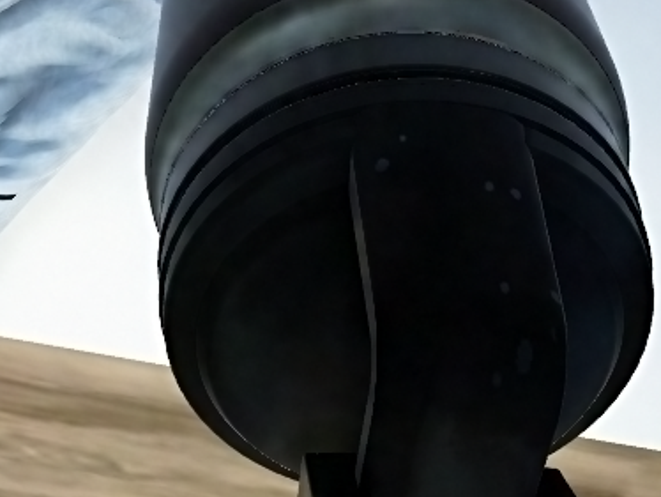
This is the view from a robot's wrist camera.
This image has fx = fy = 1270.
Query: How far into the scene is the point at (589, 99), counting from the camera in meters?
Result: Roughly 0.20 m from the viewpoint.
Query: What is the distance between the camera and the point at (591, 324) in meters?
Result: I'd estimate 0.18 m.
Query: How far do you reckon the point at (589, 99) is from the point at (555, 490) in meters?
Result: About 0.07 m apart.
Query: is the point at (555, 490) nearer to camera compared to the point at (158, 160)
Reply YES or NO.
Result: YES.
